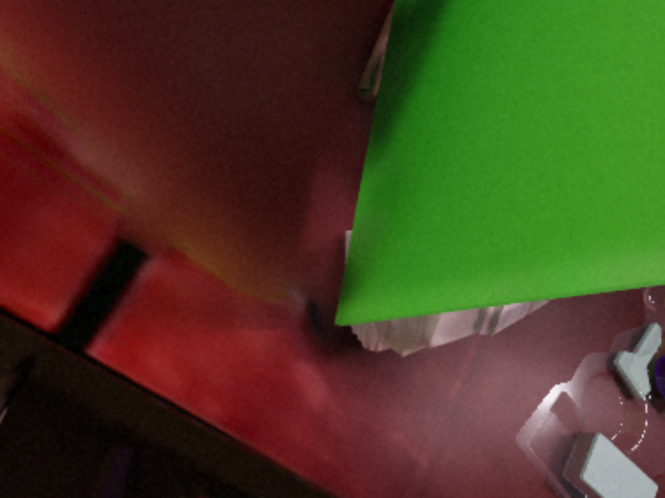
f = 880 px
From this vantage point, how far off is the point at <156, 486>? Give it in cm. 80.9 cm
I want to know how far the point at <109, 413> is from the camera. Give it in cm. 79.7 cm
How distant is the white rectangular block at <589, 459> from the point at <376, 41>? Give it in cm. 27.4 cm
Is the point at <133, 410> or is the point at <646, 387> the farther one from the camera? the point at <133, 410>
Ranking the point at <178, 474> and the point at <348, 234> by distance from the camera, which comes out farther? the point at <178, 474>
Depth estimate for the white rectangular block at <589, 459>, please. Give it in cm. 52.2 cm
